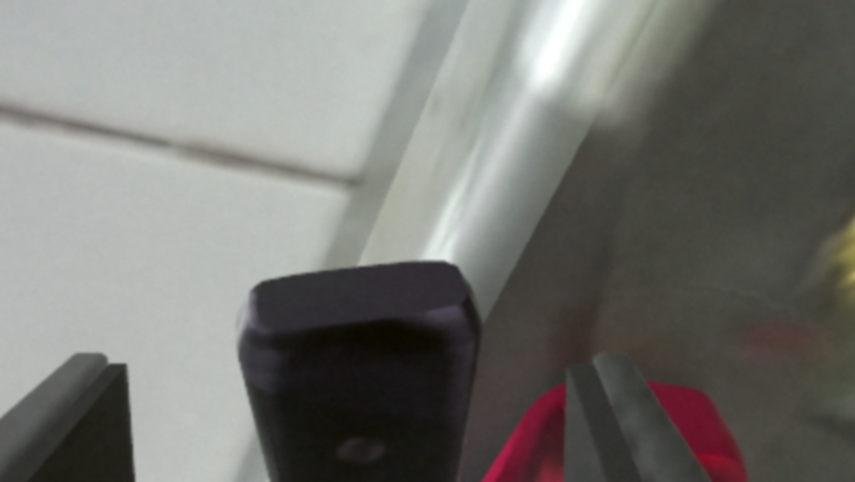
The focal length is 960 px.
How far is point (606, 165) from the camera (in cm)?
14.4
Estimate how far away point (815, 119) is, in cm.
14.6
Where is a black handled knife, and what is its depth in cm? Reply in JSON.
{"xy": [336, 438], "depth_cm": 11.9}
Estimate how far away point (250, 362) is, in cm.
11.1
